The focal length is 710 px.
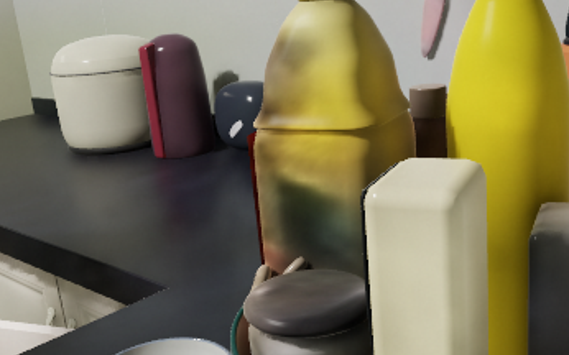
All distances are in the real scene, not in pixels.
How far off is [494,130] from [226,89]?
957 mm

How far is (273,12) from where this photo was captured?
1.343 metres

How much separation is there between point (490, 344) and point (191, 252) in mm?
474

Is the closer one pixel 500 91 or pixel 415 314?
pixel 415 314

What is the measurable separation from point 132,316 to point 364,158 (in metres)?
0.378

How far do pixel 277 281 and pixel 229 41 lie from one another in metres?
1.075

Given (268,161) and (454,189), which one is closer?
(454,189)

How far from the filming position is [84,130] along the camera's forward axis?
145.0cm

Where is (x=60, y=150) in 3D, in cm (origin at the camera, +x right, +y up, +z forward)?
(-49.1, 5.9, 156.2)

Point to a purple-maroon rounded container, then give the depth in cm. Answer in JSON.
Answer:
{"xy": [171, 59], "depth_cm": 132.7}

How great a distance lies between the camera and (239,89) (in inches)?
52.04

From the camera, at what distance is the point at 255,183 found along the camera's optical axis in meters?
0.490

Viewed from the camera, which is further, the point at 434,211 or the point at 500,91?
the point at 500,91

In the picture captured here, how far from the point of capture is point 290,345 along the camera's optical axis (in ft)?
1.282

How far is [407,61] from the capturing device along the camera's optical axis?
3.801 ft

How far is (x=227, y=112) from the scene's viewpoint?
1.337 metres

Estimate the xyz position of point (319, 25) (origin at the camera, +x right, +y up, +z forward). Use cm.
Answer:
(2.2, 9.3, 43.8)

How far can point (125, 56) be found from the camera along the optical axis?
1.431 metres
